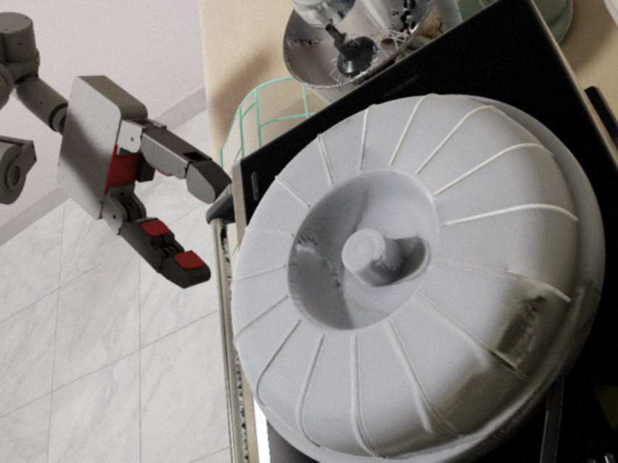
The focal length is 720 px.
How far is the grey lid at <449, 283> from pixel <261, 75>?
34.2 inches
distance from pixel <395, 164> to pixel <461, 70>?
5.2 inches
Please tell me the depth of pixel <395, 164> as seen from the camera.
20.3 inches
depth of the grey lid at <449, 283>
17.7 inches
